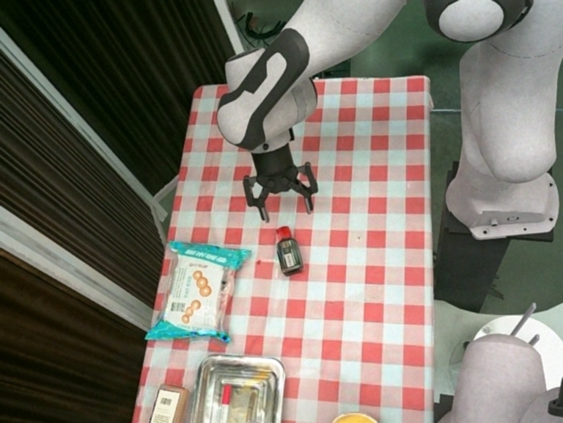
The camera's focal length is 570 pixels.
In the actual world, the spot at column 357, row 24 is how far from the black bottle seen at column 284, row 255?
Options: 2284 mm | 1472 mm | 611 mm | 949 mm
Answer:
611 mm
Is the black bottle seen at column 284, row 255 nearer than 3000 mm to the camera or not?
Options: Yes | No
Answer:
Yes
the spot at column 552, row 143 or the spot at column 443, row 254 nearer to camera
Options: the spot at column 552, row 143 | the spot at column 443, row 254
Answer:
the spot at column 552, row 143
